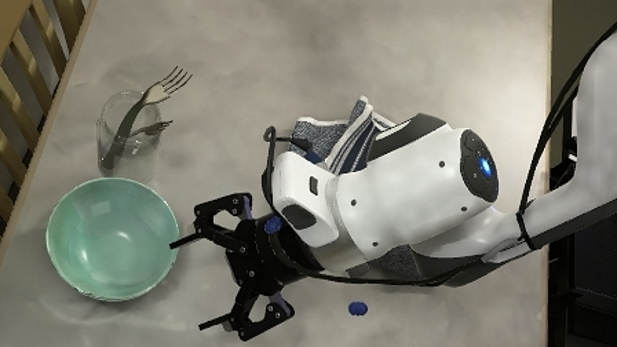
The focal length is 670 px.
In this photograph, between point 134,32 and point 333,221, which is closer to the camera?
point 333,221

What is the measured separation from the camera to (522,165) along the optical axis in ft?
3.508

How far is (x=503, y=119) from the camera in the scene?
1.095 metres

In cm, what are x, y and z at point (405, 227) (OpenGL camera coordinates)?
(8.6, -4.8, -59.8)

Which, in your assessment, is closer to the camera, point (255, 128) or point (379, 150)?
point (379, 150)

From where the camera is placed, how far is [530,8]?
1210mm

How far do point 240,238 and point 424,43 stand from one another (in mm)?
566

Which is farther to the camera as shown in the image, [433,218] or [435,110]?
[435,110]

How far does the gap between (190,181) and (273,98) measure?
0.598 ft

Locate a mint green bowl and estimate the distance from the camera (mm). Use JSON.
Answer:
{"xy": [132, 232], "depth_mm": 849}

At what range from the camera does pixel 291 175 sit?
0.611 meters

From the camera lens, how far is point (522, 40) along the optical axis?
3.853 feet

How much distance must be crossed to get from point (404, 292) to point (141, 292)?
366 millimetres

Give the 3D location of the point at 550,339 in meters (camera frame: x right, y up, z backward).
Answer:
(0.556, -0.382, -1.536)

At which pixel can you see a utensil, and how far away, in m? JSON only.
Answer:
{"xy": [159, 95], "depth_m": 0.779}

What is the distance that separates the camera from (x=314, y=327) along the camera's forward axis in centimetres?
87.5

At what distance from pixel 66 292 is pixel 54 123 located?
0.228m

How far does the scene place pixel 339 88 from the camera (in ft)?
3.386

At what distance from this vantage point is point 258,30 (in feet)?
3.389
